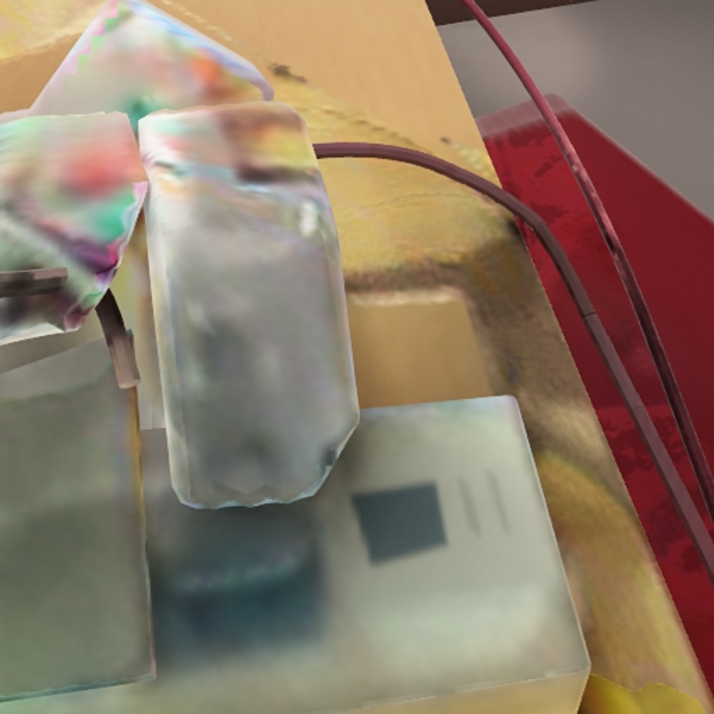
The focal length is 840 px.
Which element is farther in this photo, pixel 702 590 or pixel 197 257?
pixel 702 590

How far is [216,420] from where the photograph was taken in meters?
0.16

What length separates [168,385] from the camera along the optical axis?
0.555 ft

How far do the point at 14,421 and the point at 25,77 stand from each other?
0.25m

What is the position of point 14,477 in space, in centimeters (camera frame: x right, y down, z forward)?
(-7.6, 2.7, 18.8)

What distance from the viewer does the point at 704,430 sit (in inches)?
29.24

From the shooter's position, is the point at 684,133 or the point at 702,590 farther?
the point at 684,133

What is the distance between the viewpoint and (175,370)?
16.5cm

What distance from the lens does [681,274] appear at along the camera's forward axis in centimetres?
82.6

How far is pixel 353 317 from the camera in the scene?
269 mm

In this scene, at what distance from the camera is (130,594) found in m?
0.17

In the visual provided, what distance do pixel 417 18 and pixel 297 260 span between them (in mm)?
253

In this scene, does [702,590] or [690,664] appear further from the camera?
[702,590]

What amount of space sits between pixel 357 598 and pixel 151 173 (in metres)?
0.10

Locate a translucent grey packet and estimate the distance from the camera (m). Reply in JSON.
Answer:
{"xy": [234, 258], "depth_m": 0.171}

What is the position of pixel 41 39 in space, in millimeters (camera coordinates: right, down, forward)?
(-153, -154, 408)

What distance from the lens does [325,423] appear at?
0.17 metres

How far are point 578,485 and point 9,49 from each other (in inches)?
13.49
